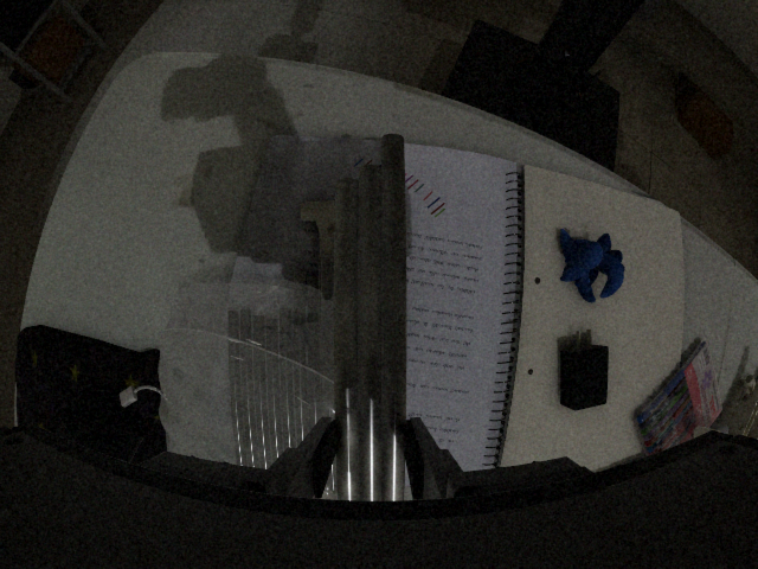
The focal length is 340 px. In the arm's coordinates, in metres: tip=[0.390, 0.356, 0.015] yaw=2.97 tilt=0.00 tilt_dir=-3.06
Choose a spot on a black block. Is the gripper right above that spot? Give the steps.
Black block: at (585, 383)
Spot straight below the gripper: (373, 383)
Offset right in the image ≈ 0.181 m
Offset up in the image ≈ -0.012 m
Image right, in the arm's axes = (cos(yaw), sin(yaw)) = (cos(2.97), sin(2.97)) = (-0.985, 0.171)
Image up, in the arm's axes = (-sin(yaw), cos(yaw)) = (-0.171, -0.985)
Move = offset right × image right + offset up × image up = 0.181 × (-0.985, 0.171) + (-0.012) × (-0.171, -0.985) = (-0.176, 0.043) m
Goal = tip + move = (0.390, 0.356) + (-0.176, 0.043) = (0.214, 0.399) m
Length of the move = √((-0.176)² + 0.043²) = 0.181 m
Lined up (within 0.02 m)? 0.181 ≥ 0.02, so no
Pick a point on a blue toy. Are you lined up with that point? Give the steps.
Blue toy: at (580, 259)
Spot straight below the gripper: (373, 383)
Offset right in the image ≈ 0.173 m
Offset up in the image ≈ 0.094 m
Image right, in the arm's axes = (cos(yaw), sin(yaw)) = (cos(2.97), sin(2.97)) = (-0.985, 0.171)
Image up, in the arm's axes = (-sin(yaw), cos(yaw)) = (-0.171, -0.985)
Move = offset right × image right + offset up × image up = 0.173 × (-0.985, 0.171) + 0.094 × (-0.171, -0.985) = (-0.186, -0.063) m
Goal = tip + move = (0.390, 0.356) + (-0.186, -0.063) = (0.204, 0.293) m
Length of the move = √((-0.186)² + (-0.063)²) = 0.196 m
Lined up (within 0.02 m)? 0.196 ≥ 0.02, so no
